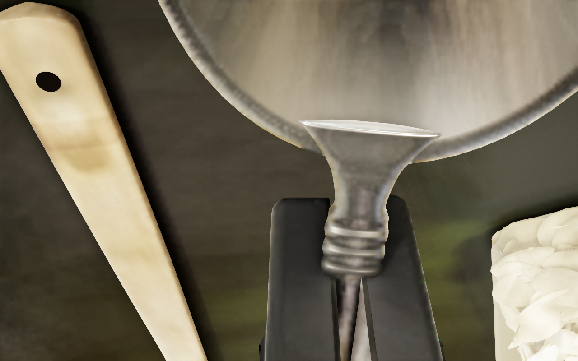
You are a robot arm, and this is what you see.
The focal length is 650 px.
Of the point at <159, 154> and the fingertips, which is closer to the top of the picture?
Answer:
the point at <159, 154>
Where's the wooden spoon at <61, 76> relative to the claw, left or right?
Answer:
left
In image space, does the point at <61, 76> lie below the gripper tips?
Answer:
no
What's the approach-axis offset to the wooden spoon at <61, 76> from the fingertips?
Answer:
~0.080 m
